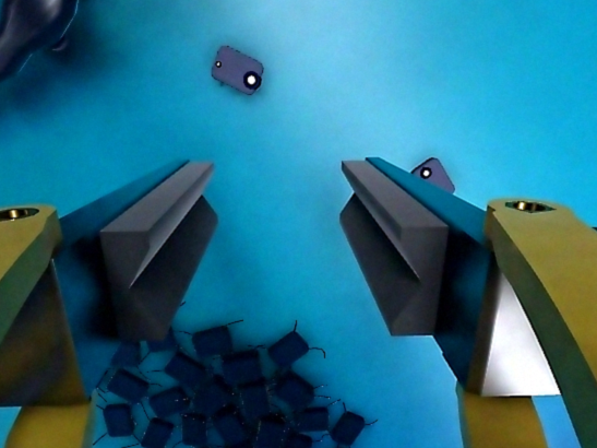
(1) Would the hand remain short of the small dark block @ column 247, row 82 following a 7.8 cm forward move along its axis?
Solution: No
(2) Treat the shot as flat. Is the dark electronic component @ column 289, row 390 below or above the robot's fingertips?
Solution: Below
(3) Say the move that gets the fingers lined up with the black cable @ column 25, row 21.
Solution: 7.6 cm to the left and 5.0 cm up
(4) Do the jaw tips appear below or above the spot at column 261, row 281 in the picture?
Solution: Above
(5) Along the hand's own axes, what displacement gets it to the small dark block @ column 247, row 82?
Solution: 1.2 cm to the left, 3.3 cm up and 4.3 cm forward
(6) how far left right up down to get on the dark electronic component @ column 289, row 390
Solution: 0.4 cm to the right and 10.8 cm down
